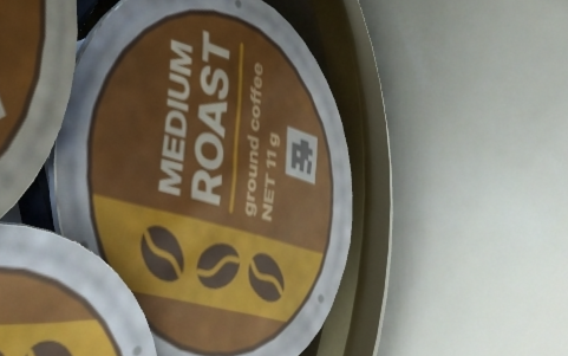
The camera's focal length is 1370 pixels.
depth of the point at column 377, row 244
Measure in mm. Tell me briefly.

Its depth is about 202 mm.

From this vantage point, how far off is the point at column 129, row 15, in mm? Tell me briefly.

159 mm or so.

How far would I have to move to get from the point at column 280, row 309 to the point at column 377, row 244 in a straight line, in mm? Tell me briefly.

About 32 mm.

